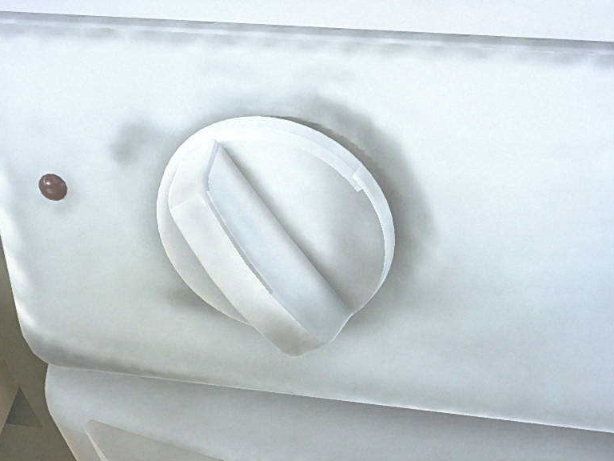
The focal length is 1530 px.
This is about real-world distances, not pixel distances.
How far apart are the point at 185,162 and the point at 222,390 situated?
0.093 meters

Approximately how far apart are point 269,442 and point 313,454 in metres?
0.012

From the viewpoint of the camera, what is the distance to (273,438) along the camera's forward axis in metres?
0.396

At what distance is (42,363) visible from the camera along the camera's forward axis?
454mm

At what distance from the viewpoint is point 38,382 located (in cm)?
46.4

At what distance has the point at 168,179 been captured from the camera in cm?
34.3

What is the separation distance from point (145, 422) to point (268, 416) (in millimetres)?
33

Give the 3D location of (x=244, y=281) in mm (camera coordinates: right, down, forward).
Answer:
(-13, 11, 327)

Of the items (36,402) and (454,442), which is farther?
(36,402)

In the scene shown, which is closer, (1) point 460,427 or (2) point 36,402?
(1) point 460,427

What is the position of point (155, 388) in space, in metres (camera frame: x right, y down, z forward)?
(-0.041, 0.042, 0.411)

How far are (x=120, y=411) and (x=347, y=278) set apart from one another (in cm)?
9.6

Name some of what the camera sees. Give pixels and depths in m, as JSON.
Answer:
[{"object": "stove knob", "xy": [329, 228], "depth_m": 0.337}]

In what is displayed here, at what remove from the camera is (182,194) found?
1.067 ft

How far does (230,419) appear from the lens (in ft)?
1.317

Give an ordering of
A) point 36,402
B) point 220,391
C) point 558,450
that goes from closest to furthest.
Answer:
point 558,450, point 220,391, point 36,402

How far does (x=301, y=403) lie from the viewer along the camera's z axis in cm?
40.1

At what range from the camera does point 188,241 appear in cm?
32.7
